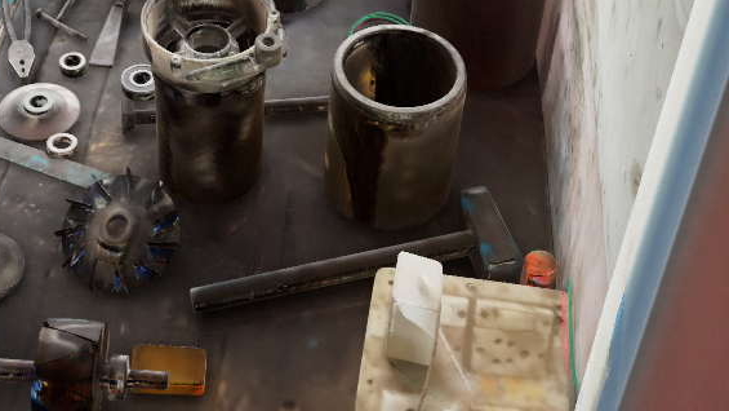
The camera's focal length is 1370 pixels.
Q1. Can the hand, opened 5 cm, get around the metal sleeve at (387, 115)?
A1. No

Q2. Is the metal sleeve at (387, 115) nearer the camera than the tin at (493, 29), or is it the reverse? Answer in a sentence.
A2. Between the tin at (493, 29) and the metal sleeve at (387, 115), the nearer to the camera turns out to be the metal sleeve.

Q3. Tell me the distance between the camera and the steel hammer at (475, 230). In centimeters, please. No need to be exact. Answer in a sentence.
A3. The steel hammer at (475, 230) appears at a camera distance of 118 cm.

